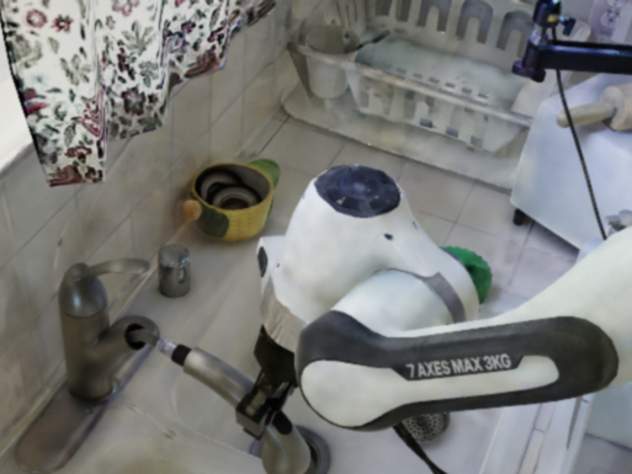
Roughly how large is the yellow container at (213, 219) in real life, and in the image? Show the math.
Actual size ≈ 11.8 cm
Edge pixels: (190, 200), (273, 200)
Size in the image = 273 - 190 = 83 px
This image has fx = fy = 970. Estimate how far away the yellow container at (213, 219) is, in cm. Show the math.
Distance = focal length * actual size / size in the image = 970 * 11.8 / 83 = 137.9 cm
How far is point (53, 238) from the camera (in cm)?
107.3
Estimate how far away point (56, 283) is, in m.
1.11
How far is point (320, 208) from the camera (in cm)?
76.9
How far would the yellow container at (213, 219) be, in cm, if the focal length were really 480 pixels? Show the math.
Distance = focal length * actual size / size in the image = 480 * 11.8 / 83 = 68.2 cm
